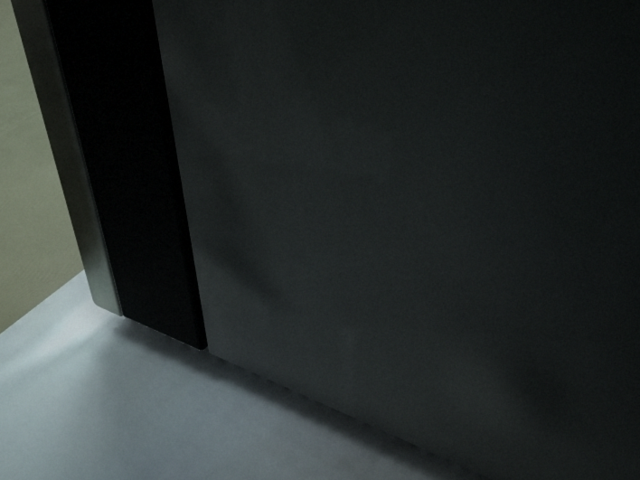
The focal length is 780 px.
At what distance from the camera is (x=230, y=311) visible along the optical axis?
195 mm

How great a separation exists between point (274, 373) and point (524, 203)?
0.297 feet

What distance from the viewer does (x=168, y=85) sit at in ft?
0.535

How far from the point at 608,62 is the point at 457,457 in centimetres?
10.0

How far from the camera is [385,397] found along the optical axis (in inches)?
7.12

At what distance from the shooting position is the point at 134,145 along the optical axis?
178mm

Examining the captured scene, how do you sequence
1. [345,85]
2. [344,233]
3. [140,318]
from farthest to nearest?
[140,318] > [344,233] > [345,85]

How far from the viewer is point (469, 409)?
0.168m

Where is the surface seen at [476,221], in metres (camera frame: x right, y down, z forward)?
(0.028, -0.003, 0.140)

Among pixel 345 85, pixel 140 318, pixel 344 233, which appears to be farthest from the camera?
pixel 140 318

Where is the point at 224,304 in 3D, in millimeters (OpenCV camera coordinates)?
(-24, 16, 195)

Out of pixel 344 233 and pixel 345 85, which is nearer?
pixel 345 85

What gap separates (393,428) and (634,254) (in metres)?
0.079

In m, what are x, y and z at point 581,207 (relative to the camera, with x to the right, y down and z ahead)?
(0.042, -0.005, 0.127)

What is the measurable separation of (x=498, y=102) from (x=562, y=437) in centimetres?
7.2

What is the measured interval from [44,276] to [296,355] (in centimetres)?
91.6

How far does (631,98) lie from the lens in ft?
0.373

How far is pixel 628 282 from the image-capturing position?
13.0 centimetres

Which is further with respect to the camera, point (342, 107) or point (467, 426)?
point (467, 426)

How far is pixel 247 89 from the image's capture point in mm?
152

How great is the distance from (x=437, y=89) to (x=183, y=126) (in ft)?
0.201

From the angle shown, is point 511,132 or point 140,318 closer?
point 511,132

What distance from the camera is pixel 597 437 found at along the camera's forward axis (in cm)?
15.3
